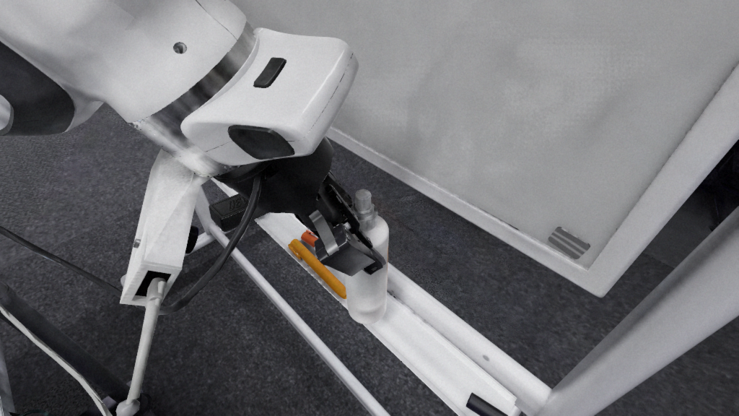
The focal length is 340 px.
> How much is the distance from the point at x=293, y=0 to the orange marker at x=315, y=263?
34.8 centimeters
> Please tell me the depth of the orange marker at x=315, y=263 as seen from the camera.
52.6 centimeters
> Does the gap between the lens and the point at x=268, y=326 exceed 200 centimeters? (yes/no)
no
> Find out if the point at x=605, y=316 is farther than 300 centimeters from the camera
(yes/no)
no
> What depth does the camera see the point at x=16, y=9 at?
12.6 centimeters
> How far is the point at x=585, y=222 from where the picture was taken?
24.2 centimeters
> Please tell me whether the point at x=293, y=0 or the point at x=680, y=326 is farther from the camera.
the point at x=293, y=0
